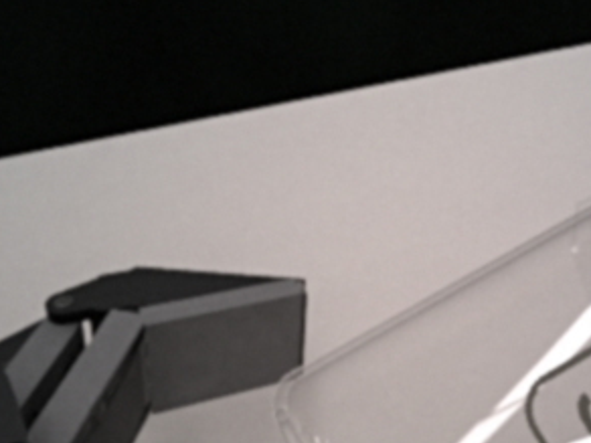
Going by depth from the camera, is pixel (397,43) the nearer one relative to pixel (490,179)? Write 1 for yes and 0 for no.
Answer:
0
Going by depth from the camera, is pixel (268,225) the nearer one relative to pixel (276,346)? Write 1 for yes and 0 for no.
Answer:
0
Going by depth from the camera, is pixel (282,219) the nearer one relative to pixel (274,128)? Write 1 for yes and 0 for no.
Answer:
1
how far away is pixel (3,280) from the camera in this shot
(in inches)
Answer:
13 inches
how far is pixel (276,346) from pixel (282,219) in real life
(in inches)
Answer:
4 inches
